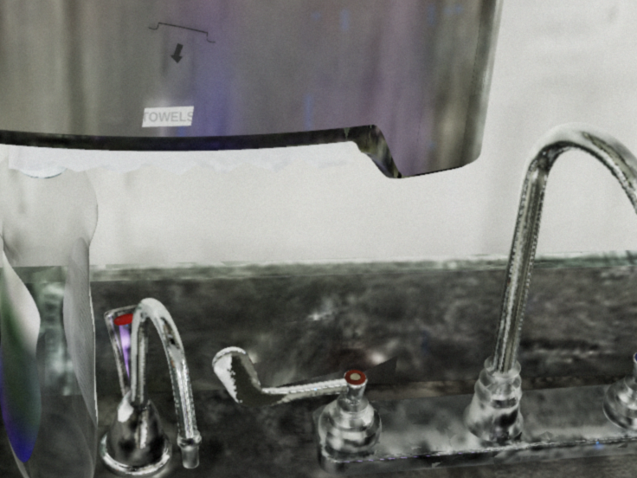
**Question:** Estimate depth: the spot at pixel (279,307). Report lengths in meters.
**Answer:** ~1.37 m

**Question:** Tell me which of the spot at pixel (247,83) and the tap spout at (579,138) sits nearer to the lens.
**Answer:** the spot at pixel (247,83)

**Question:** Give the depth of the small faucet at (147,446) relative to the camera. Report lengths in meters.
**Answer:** ~1.34 m

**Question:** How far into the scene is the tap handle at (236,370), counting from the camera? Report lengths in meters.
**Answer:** ~1.30 m

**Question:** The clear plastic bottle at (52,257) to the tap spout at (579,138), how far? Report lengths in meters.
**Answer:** ~0.32 m

